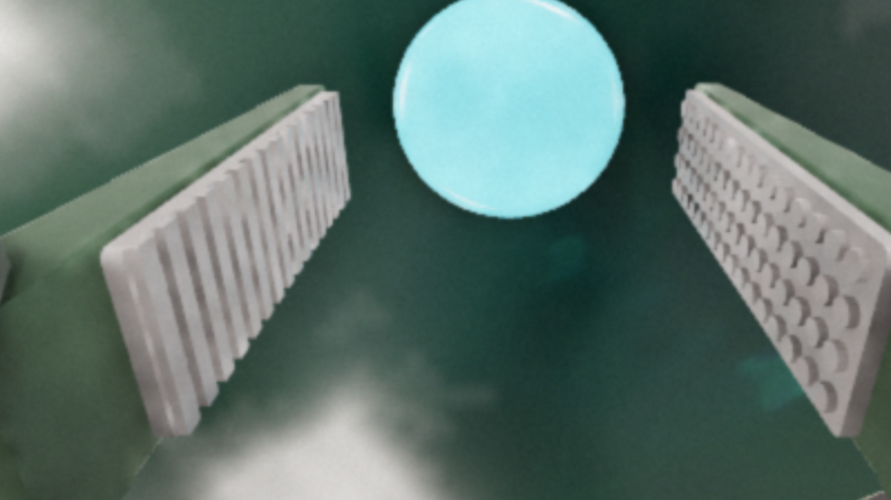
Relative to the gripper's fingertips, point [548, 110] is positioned 0.8 cm right, 0.3 cm up and 1.3 cm forward.
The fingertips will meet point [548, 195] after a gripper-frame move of 0.9 cm right, 1.8 cm down and 1.4 cm forward.
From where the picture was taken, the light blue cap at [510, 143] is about 13.6 cm away.
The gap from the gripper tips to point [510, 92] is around 1.4 cm.
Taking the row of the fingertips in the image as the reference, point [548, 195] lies below it.
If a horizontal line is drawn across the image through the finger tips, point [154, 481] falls below it.
